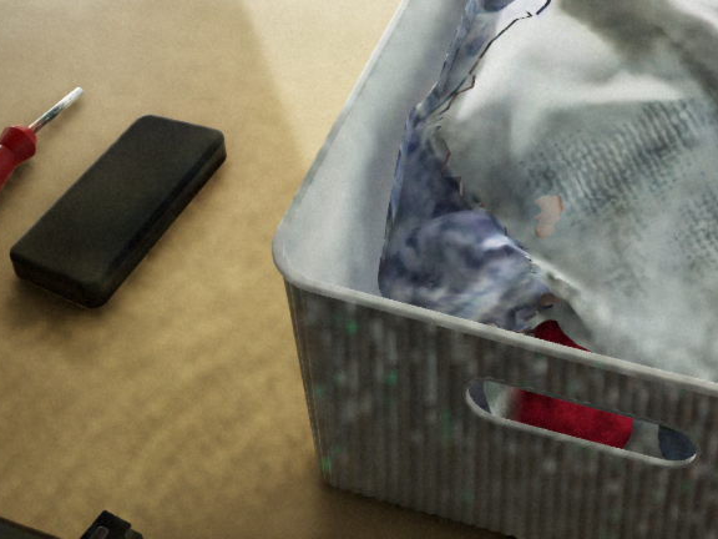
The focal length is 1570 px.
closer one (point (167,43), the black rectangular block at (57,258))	the black rectangular block at (57,258)
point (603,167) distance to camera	73.5cm
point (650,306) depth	71.1cm
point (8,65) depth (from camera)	102.3cm
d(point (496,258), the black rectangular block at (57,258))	27.8cm
